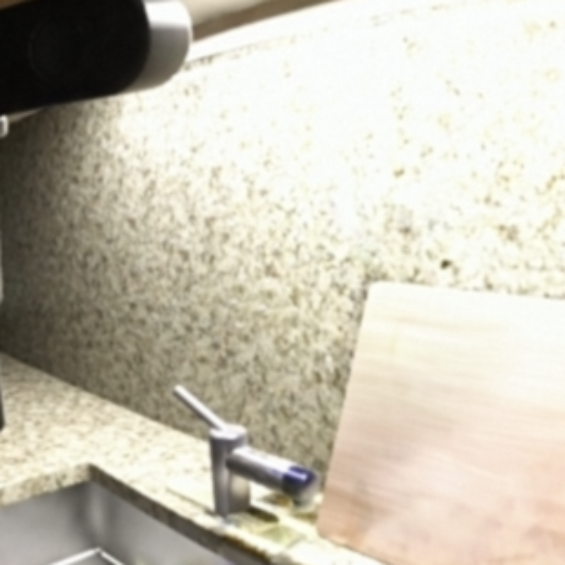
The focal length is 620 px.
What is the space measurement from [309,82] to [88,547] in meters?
0.776

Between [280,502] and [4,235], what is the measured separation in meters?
1.095

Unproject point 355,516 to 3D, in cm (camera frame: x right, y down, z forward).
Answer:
(7.7, 25.4, 63.9)

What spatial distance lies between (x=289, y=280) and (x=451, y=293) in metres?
0.241

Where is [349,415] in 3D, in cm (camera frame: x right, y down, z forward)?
(7.4, 14.7, 67.9)

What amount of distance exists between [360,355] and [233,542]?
25.9 centimetres

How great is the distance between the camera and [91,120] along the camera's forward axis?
44.54 inches

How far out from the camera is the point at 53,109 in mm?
1246

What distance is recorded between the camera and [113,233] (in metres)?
1.102

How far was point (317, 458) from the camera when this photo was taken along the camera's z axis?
2.638 feet

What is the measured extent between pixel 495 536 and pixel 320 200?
1.434 feet

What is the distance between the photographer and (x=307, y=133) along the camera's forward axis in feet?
2.503

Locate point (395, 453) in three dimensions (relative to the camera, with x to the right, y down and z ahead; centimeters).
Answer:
(11.7, 17.9, 62.8)

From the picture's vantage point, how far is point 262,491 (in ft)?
2.601

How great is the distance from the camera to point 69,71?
0.150 m

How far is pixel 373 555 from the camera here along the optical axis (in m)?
0.611

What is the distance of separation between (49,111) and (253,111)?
65.0 centimetres

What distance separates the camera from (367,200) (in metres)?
0.709
